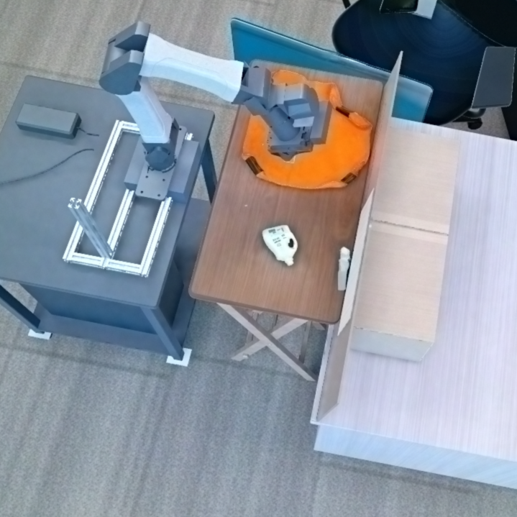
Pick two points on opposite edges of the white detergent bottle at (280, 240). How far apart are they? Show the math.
True span ≈ 8.7 cm
Edge pixels: (272, 228), (293, 259)
Span in the image = √((293 − 272)² + (259 − 228)²) = 37 px
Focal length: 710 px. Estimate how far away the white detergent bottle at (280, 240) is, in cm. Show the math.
Depth = focal length × true span / span in the image = 710 × 8.7 / 37 = 166.9 cm
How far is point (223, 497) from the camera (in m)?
2.10
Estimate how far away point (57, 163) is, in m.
1.73
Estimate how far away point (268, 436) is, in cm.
217.6
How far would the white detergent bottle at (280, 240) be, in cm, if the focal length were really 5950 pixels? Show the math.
Depth = focal length × true span / span in the image = 5950 × 8.7 / 37 = 1399.1 cm
